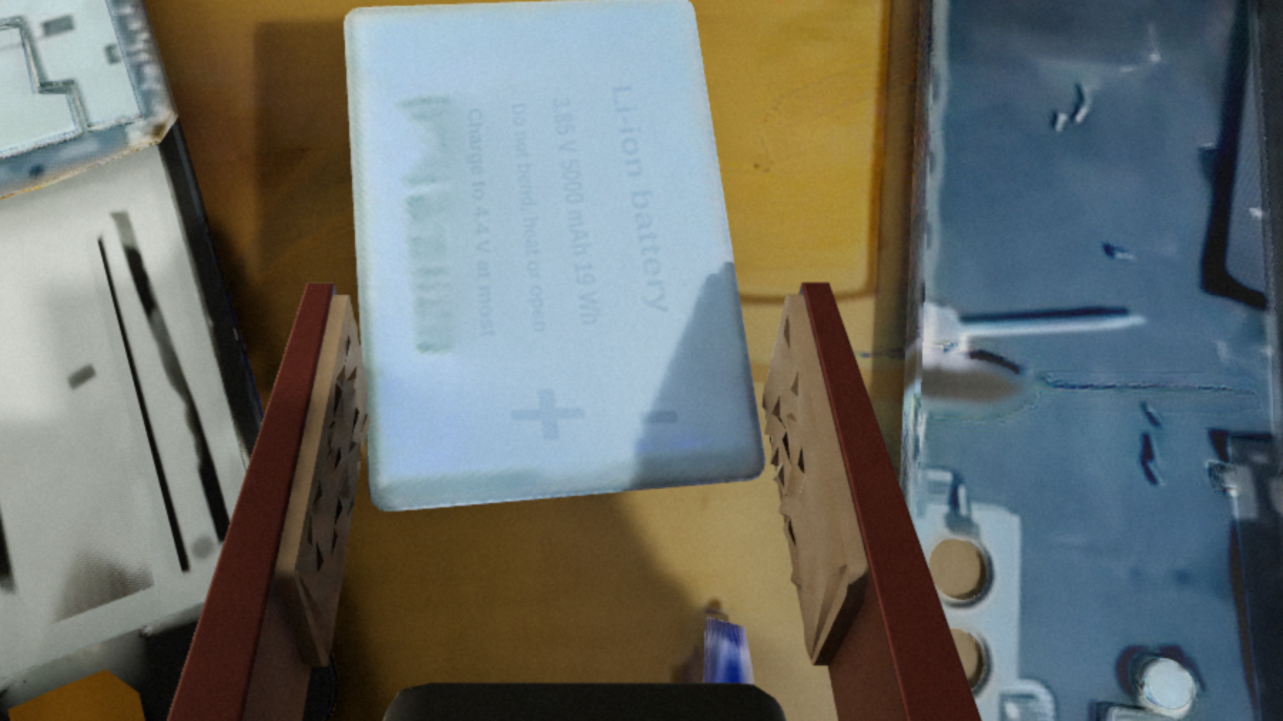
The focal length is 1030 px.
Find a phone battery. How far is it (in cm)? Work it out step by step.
Pixel: (615, 238)
Endpoints: (541, 1), (567, 495)
Size in the image = √((567 - 541)² + (495 - 1)²) = 495 px
Real size ≈ 7.3 cm
Depth = focal length × real size / size in the image = 1030 × 7.3 / 495 = 15.2 cm
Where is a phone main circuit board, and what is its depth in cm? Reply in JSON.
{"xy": [63, 94], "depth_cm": 19.7}
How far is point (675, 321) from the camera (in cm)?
14.4
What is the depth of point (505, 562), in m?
0.18
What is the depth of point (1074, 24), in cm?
21.3
